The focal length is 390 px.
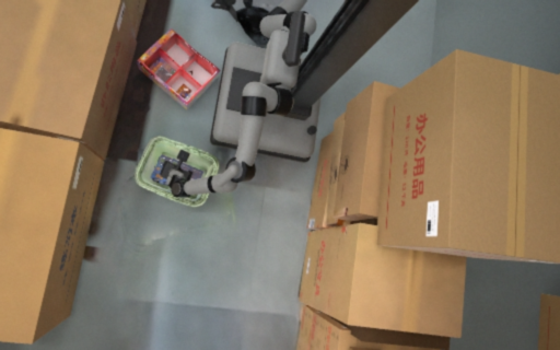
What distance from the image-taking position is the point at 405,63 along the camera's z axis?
221.0 centimetres

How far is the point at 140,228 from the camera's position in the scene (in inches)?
70.12

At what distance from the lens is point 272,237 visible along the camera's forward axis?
1.911m

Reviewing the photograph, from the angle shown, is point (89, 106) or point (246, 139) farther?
point (89, 106)

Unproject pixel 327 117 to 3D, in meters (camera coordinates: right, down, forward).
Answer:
(0.250, -0.302, 2.060)

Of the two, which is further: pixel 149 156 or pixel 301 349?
pixel 301 349

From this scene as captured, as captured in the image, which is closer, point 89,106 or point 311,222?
point 89,106

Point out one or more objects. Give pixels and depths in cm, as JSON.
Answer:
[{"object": "red divided tray", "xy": [168, 42], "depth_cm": 185.1}, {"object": "stacked carton", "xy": [349, 191], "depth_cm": 146.8}]

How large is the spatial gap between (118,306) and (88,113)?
86.2 centimetres

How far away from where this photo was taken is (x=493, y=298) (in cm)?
214.1

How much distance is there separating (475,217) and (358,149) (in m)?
0.549

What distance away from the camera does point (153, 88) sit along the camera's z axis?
1.877 meters

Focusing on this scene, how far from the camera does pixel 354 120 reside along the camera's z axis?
5.100 ft

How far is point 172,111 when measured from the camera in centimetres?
188.3

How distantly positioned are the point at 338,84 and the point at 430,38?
65.9 cm

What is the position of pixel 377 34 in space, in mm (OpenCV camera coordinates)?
(266, -382, 1064)

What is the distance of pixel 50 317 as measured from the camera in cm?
140.6

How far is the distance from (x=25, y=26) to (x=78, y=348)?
1.291 m
